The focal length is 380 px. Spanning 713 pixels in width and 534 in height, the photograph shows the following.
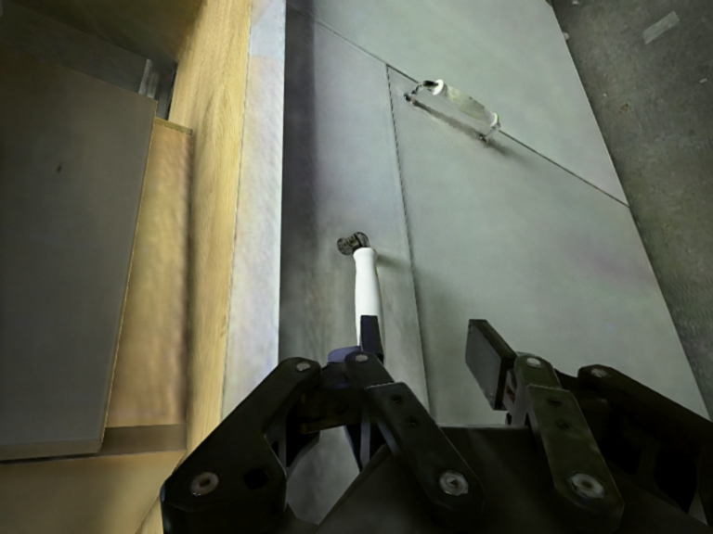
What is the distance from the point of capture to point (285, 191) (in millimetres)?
274

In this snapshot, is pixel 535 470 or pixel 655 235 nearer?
pixel 535 470

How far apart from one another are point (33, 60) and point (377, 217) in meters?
0.363

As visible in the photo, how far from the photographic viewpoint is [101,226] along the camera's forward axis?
0.879ft

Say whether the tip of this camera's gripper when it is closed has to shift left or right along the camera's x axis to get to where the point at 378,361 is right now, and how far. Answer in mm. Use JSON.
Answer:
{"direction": "left", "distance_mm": 22}

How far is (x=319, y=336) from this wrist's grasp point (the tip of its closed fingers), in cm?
9.3

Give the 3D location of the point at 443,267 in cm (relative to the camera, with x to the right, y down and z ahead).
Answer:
(8.1, 0.0, 35.0)

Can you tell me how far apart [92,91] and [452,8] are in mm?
516

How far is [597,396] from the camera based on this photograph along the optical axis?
118mm

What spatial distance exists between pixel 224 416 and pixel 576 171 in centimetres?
68.7

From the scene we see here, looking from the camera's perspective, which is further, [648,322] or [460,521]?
[648,322]

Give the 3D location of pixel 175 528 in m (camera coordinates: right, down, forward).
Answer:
(-0.034, 0.049, 0.071)

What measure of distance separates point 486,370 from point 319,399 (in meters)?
0.069

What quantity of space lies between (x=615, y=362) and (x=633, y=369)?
48mm

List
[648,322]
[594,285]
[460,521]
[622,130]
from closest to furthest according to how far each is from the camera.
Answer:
[460,521], [594,285], [648,322], [622,130]

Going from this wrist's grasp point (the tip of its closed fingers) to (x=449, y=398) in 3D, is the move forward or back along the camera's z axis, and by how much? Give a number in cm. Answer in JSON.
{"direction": "forward", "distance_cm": 12.4}

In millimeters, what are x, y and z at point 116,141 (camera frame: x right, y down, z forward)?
(-216, -113, 340)

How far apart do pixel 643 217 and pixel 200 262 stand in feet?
3.029

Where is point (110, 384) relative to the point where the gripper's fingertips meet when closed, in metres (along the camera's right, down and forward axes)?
(-0.161, 0.031, 0.028)

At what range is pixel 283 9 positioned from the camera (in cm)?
31.4

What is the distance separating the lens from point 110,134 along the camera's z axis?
342 mm

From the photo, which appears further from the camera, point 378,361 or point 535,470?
point 378,361

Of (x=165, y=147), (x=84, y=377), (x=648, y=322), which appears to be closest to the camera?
(x=84, y=377)

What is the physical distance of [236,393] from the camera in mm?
187

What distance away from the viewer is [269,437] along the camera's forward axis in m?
0.093

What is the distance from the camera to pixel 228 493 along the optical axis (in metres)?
0.072

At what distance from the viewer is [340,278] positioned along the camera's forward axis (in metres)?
0.274
